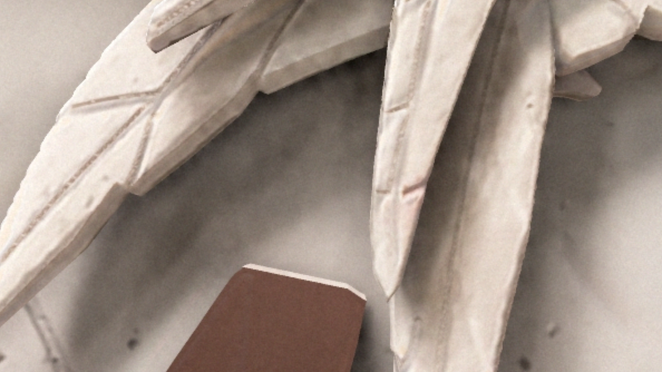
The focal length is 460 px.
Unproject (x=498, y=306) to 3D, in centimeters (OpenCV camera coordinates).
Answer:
(5.2, 3.8, 14.3)

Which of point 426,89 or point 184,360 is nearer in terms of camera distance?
point 426,89

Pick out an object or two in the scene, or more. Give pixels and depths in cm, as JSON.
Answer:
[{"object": "white palm leaves", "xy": [535, 43], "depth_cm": 15.5}]

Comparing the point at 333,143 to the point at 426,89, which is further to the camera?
the point at 333,143

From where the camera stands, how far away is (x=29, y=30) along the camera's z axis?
191 mm

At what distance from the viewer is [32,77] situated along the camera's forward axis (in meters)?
0.189

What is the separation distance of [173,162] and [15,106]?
8.0 centimetres

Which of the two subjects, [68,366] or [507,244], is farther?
[68,366]

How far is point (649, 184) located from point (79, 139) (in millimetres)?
213

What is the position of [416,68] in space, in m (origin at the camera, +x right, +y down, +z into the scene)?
(0.025, -0.035, 0.136)

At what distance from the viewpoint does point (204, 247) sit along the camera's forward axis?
181 millimetres

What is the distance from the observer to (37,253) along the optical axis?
15.6 cm

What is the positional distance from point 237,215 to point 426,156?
0.083 meters

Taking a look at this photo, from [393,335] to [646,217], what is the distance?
11.4cm

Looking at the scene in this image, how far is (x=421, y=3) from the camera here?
137 mm

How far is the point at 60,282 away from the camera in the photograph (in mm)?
181

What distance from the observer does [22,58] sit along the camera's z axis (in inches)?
7.47

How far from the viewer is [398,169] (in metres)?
0.134
